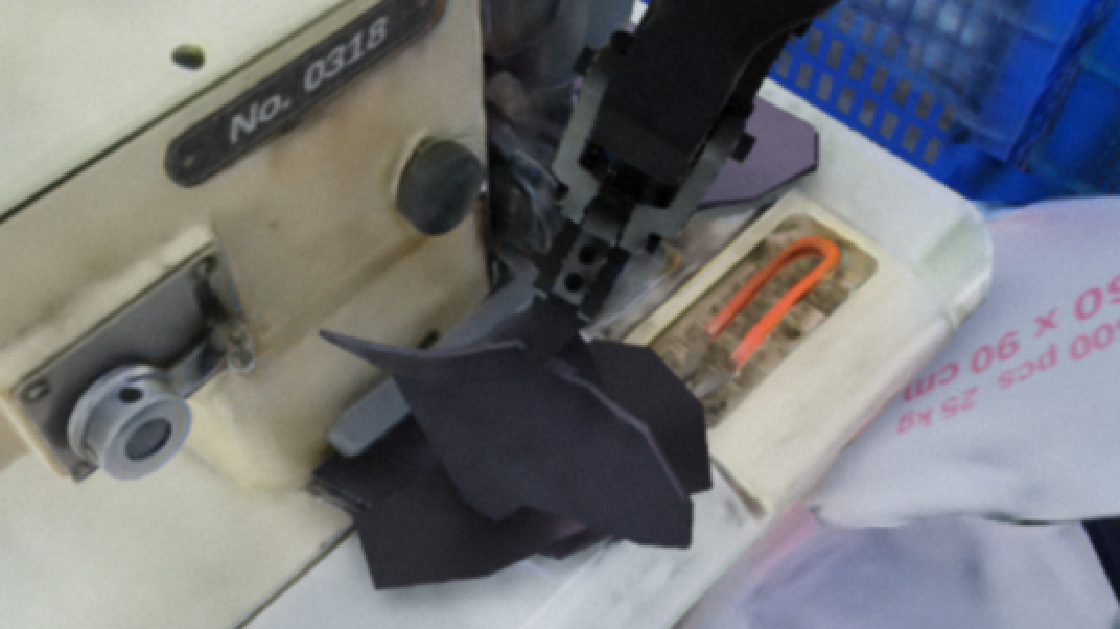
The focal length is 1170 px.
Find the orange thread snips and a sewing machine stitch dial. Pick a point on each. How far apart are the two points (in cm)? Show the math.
Orange thread snips: pixel (740, 354), depth ≈ 53.8 cm
Sewing machine stitch dial: pixel (143, 425), depth ≈ 37.3 cm
Offset across the image ≈ 23.2 cm
Depth offset = 53.8 - 37.3 = 16.5 cm
Total distance = √(offset across the image² + depth offset²) = √(23.2² + 16.5²) = 28.5 cm
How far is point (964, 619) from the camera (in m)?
0.634
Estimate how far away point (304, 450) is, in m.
0.511
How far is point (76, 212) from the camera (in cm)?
33.7
